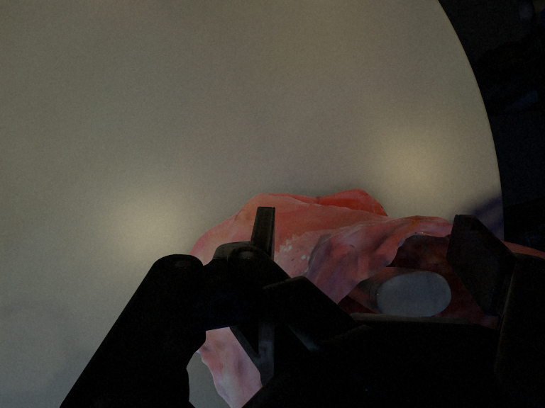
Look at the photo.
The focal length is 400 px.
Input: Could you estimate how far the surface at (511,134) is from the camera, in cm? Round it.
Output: 127 cm.
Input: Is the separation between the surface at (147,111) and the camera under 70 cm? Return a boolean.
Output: True
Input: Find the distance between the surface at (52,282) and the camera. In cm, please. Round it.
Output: 36 cm.
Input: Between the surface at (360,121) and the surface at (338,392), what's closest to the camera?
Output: The surface at (338,392).
